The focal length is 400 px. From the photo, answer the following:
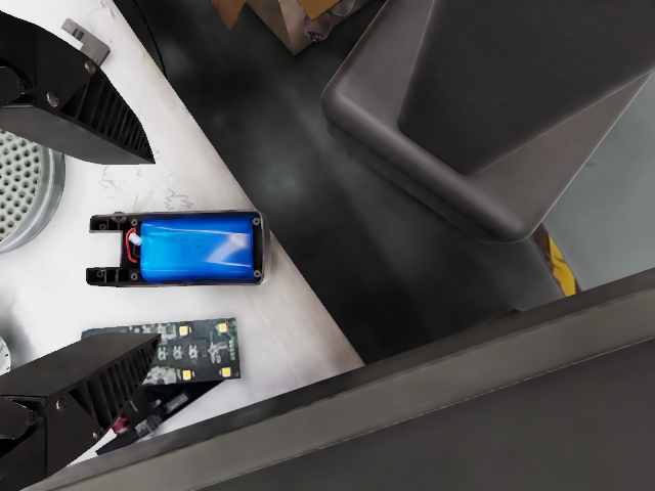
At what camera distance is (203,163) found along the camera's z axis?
26.0cm

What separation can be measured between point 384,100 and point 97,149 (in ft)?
2.112

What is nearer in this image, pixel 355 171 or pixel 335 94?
pixel 335 94

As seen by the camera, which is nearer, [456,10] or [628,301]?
[628,301]

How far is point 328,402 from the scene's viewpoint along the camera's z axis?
0.527ft

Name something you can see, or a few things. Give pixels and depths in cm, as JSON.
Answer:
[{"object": "small bracket", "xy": [96, 47], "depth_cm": 25.6}, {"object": "black housing", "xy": [244, 232], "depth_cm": 23.3}]

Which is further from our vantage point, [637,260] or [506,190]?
[637,260]

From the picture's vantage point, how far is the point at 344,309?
98.0 cm

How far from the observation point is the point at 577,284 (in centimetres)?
93.5

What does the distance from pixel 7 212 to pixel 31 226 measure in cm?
2.0

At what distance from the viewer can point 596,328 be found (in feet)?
0.501

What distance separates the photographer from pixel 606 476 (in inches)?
6.66

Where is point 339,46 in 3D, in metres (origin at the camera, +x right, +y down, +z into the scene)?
(0.029, -0.491, 0.977)

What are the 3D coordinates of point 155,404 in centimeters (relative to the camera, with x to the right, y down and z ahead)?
(-11.2, 10.3, 25.7)

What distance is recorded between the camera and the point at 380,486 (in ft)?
0.576

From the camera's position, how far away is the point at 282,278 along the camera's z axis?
263mm

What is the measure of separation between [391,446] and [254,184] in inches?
34.75

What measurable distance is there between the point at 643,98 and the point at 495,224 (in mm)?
565
